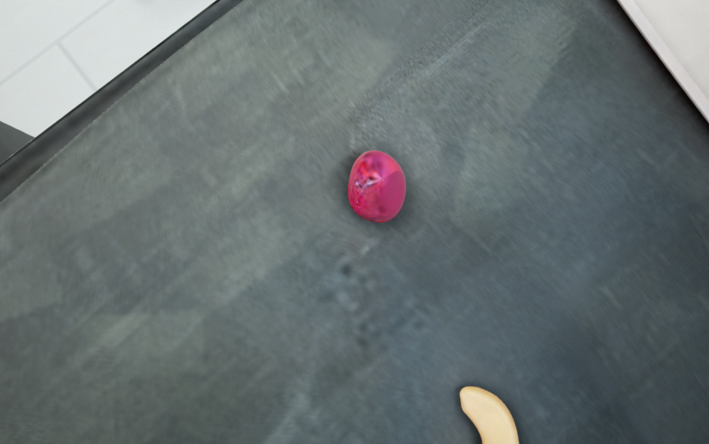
(1) Please report the distance between the lens and the point at (540, 363).
[a] 0.207m [b] 0.290m
Solution: [b] 0.290m
(2) Need depth of the point at (196, 74) from the camera.
[a] 0.466m [b] 0.317m [c] 0.216m
Solution: [b] 0.317m
(3) Distance of the point at (312, 41) from the lens?
[a] 1.680m [b] 0.966m [c] 0.319m [d] 0.555m
Solution: [c] 0.319m
